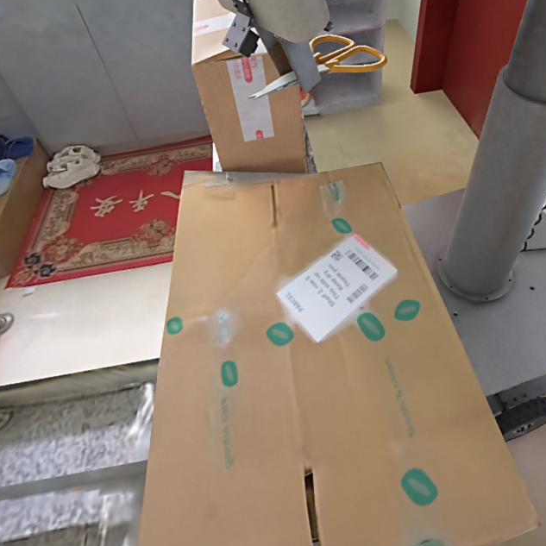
Depth to the white sneakers at pixel column 78, row 161, please.
Approximately 206.4 centimeters.

Is the light blue slippers at pixel column 0, row 178 or is the yellow handled scissors at pixel column 335, row 63 the farther one from the camera?
The light blue slippers.

The dark blue slippers at pixel column 24, row 155 — depth?
Approximately 199.7 centimeters.

In this image, which is closer: the spot at column 359, row 455 or the spot at column 234, row 313?
The spot at column 359, row 455.

Which is farther from the spot the photo was taken from, the spot at column 284, row 186 or the spot at column 53, row 187?
The spot at column 53, row 187.

How far is it from the yellow handled scissors at pixel column 335, row 63 over to the light blue slippers at pixel column 0, row 178?
Approximately 196.9 centimeters.

ok so the spot at column 128, row 198 and the spot at column 330, row 350, which one is further away from the camera in this shot
The spot at column 128, row 198.

For this image, determine the depth of the spot at column 189, row 413.
Approximately 46.0 centimeters.

